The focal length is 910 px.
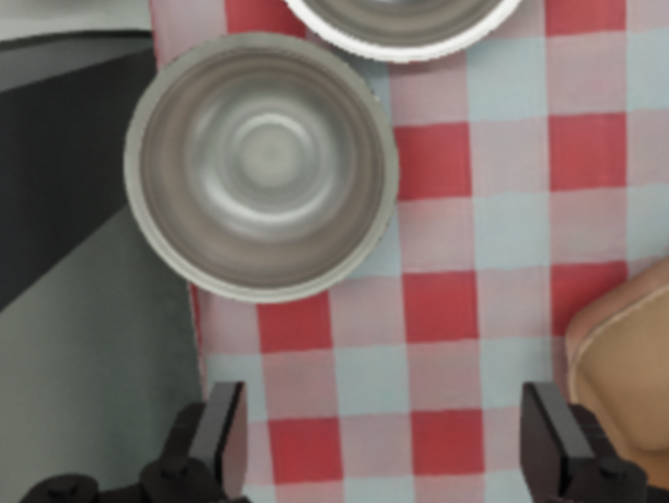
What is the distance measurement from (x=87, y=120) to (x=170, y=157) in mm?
326

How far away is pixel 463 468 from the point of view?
52.8cm

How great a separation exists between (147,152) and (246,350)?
13.0cm

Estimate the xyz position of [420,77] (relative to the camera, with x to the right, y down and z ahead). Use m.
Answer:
(0.044, -0.090, 0.464)

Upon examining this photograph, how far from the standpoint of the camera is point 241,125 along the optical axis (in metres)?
0.476

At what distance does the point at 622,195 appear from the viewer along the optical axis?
1.562 feet

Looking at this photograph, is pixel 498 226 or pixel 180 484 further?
pixel 498 226

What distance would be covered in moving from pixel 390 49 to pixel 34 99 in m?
0.332

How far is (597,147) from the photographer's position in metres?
0.469

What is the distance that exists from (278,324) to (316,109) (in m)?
0.122

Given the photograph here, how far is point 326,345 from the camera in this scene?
0.511 metres

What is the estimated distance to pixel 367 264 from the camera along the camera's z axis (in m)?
0.495

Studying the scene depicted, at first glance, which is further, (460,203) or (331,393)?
(331,393)

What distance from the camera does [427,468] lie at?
52.9 centimetres

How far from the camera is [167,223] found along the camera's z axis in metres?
0.459

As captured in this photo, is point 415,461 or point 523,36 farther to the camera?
point 415,461

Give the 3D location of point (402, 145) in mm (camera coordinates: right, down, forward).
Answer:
(36, -56, 475)

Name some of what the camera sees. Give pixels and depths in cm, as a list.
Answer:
- steel bowl (296,155): 47.8 cm
